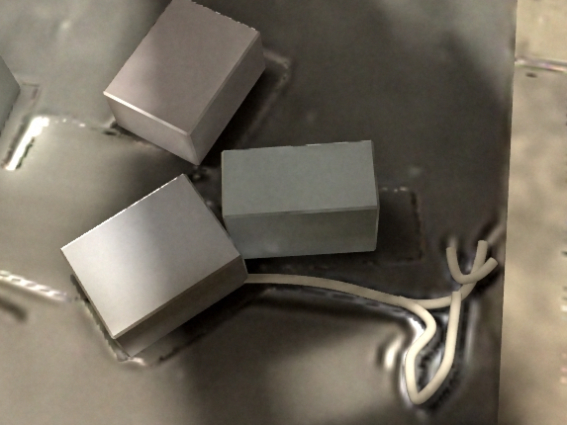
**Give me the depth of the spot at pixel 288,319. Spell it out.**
Two hundred seventeen millimetres

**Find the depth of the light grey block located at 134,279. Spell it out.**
Two hundred four millimetres

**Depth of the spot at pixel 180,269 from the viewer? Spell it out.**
Two hundred five millimetres

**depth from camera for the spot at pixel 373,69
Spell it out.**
Two hundred forty-four millimetres

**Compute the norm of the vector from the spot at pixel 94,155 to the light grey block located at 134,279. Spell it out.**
Forty-nine millimetres

